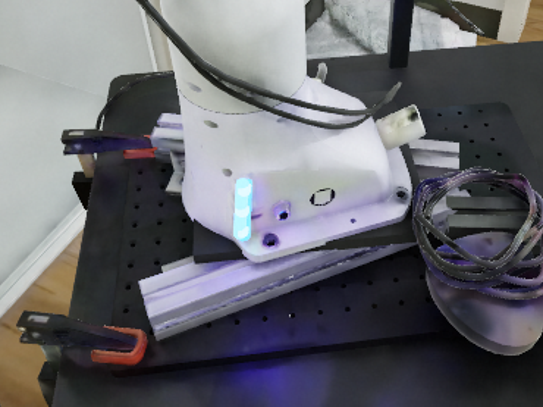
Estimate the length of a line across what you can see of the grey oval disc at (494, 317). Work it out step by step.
Physical span ≈ 8.9 cm
Endpoints: (435, 303), (542, 329)
Span in pixels = √((542 − 435)² + (329 − 303)²) = 110 px
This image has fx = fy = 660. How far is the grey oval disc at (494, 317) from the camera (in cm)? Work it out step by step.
Distance = focal length × physical span ÷ span in pixels = 660 × 8.9 ÷ 110 = 53.4 cm
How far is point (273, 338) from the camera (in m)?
0.588
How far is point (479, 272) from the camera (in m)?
0.565
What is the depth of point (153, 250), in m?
0.659
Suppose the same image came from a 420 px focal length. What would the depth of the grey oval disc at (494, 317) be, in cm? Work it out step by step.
Distance = focal length × physical span ÷ span in pixels = 420 × 8.9 ÷ 110 = 34.0 cm
